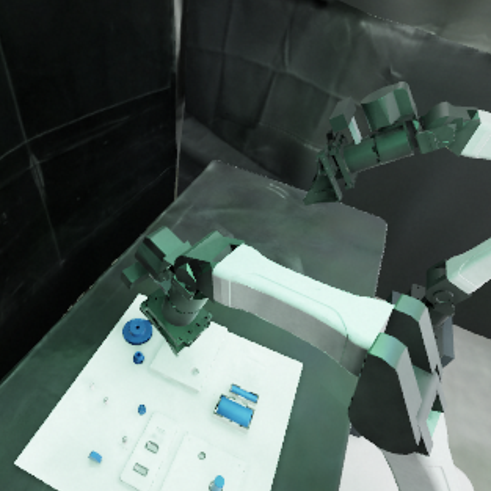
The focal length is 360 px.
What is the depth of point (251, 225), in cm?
104.4
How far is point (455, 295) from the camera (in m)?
0.736
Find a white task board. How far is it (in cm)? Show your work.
Pixel: (170, 457)
Edge pixels: (73, 382), (274, 476)
Span in pixels = sqrt((274 - 73)**2 + (476 - 382)**2) = 222 px
Actual span ~ 38.4 cm
Distance = focal length * actual span / span in pixels = 360 * 38.4 / 222 = 62.3 cm
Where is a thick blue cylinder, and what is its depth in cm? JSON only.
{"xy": [225, 408], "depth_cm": 63.0}
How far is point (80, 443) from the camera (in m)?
0.599
